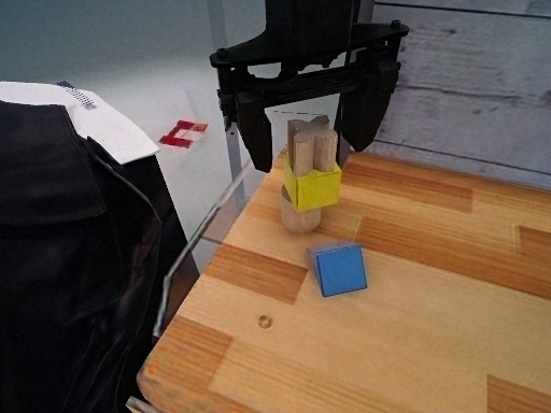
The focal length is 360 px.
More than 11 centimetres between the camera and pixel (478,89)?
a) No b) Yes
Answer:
b)
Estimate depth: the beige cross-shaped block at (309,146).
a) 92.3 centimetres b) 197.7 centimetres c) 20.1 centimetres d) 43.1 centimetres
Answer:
c)
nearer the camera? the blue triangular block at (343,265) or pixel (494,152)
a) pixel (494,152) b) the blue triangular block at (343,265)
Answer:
b)
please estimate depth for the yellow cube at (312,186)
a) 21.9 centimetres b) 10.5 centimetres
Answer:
a)
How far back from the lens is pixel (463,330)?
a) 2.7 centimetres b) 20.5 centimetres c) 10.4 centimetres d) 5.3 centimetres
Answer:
b)
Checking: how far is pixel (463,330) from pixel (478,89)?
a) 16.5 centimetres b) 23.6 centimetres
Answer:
a)
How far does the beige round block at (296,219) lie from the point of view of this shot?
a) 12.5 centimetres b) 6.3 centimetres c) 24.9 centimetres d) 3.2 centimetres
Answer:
c)
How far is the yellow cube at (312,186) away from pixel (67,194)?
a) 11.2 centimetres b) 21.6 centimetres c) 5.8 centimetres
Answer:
b)
